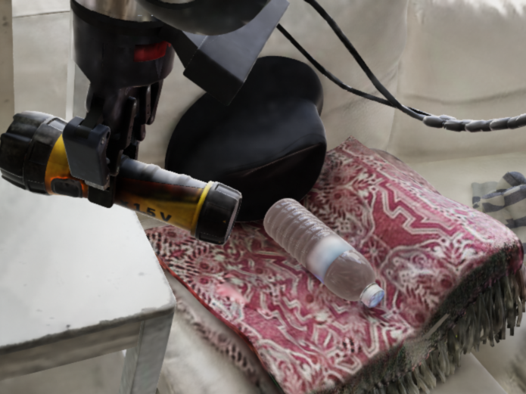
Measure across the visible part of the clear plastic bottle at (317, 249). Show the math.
True size: about 6.1 cm
Edge pixels: (303, 266), (334, 231)
Size in the image = sqrt((334 - 303)^2 + (266 - 231)^2) = 47 px
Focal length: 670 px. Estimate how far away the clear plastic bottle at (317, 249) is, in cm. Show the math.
Distance from the camera = focal length * true size / size in the image = 670 * 6.1 / 47 = 87.0 cm
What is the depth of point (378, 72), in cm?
108.6
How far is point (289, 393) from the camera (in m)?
0.754
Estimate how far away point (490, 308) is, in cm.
82.9
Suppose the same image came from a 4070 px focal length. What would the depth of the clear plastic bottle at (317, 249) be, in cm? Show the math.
Distance from the camera = focal length * true size / size in the image = 4070 * 6.1 / 47 = 528.2 cm
